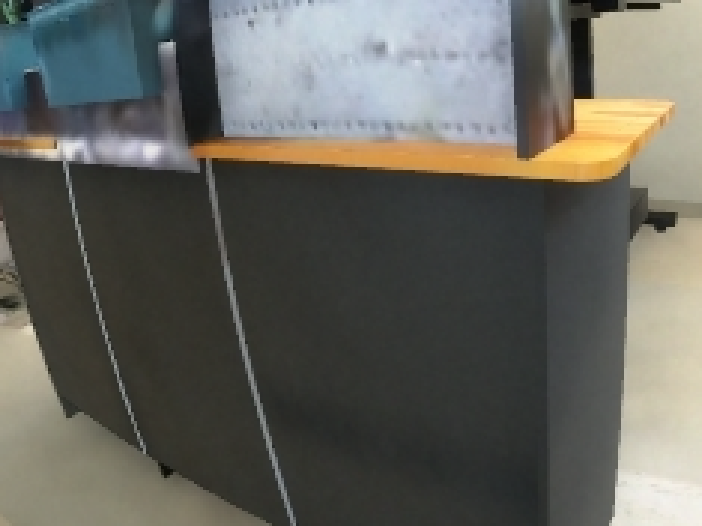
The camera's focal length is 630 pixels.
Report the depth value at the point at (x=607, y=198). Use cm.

~53.7 cm

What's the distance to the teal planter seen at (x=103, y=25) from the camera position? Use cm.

~58.0 cm

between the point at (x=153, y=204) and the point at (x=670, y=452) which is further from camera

the point at (x=670, y=452)

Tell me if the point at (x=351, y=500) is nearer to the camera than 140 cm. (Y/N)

Y

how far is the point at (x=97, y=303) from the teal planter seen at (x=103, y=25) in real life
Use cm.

~44.2 cm

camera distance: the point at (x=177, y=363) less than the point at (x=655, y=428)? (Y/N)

Y

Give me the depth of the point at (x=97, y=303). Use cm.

~88.6 cm

